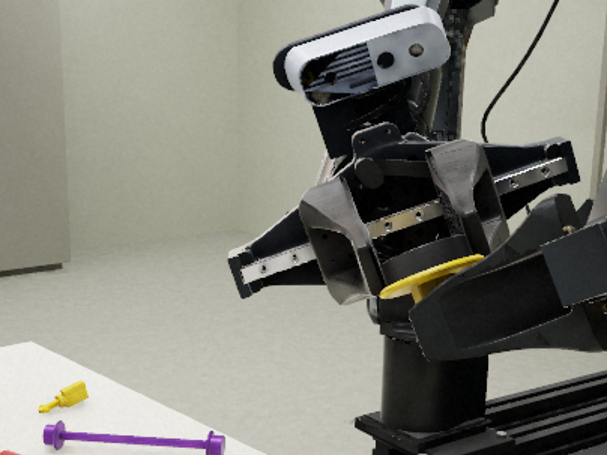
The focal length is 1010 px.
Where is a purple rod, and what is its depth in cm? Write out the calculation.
Pixel: (57, 433)
Edge pixels: (42, 435), (225, 446)
Size in pixels = √((225 − 42)² + (446 − 435)²) = 183 px
True size ≈ 17.1 cm
Distance from the camera = focal length × true size ÷ size in pixels = 1010 × 17.1 ÷ 183 = 94.4 cm
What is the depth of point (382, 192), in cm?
47.5
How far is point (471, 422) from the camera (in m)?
0.909
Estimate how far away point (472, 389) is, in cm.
90.7
